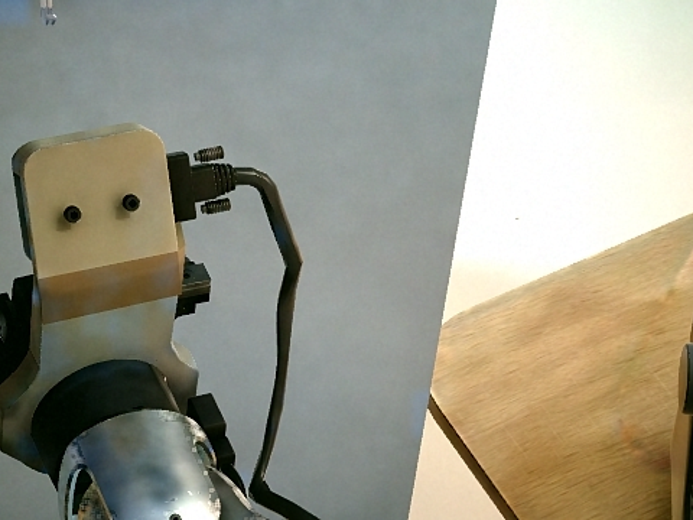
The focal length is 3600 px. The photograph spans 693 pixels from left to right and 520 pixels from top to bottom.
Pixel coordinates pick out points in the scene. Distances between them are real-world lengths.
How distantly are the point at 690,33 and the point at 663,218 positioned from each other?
18.5 cm

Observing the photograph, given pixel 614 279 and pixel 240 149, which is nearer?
pixel 240 149

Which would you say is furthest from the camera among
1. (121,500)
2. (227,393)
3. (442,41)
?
(227,393)

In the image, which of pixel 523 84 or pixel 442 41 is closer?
pixel 442 41

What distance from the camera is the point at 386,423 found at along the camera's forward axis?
1562 mm

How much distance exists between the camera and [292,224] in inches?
56.80

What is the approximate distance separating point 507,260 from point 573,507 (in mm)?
1061

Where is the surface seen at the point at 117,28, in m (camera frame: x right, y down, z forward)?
(-0.085, -0.086, 1.335)

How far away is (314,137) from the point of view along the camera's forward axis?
4.599 feet

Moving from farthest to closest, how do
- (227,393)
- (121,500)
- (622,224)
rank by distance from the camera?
1. (622,224)
2. (227,393)
3. (121,500)

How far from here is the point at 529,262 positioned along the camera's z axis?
2.575m

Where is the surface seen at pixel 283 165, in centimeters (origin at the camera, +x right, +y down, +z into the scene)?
(-2.5, -3.7, 141.2)

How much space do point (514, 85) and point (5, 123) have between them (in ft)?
4.385

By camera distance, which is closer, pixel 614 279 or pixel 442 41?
pixel 442 41

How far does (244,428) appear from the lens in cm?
154.9

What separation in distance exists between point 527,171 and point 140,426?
4.789 ft

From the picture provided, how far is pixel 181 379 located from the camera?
1.235 metres

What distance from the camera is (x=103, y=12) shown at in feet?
4.354

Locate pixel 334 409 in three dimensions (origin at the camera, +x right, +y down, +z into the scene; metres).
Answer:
(-0.005, 0.064, 1.547)

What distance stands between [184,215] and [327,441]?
0.389m

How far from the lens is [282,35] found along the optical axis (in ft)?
4.435

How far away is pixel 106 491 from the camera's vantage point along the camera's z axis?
1172mm

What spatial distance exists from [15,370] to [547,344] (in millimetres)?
401
